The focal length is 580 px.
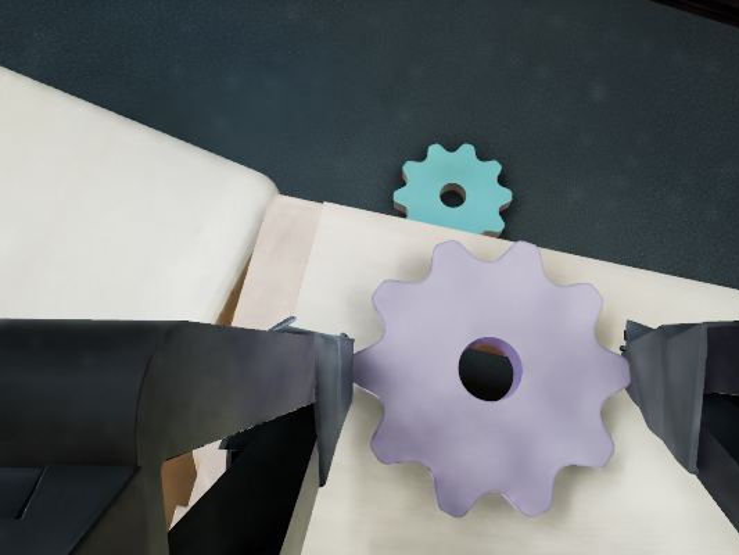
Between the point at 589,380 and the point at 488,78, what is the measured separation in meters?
0.21

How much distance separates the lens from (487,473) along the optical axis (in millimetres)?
104

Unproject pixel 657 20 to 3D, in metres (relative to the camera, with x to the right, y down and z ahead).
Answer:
(0.147, -0.131, 0.289)

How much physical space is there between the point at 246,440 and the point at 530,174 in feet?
0.72

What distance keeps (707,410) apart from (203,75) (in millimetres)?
273

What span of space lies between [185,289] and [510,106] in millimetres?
197

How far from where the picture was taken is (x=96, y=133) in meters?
0.16

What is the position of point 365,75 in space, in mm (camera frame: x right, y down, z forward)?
(-2, -100, 288)

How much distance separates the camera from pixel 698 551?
113 millimetres

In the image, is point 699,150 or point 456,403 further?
point 699,150

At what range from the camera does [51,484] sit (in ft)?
0.11

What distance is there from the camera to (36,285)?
14.8 cm

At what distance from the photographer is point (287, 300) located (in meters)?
0.13

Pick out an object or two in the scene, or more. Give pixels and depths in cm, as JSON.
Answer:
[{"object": "purple gear", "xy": [427, 323], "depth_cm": 11.1}]

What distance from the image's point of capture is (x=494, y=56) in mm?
288

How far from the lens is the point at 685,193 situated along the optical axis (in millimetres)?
265

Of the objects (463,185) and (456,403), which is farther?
(463,185)

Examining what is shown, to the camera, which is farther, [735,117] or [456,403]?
[735,117]
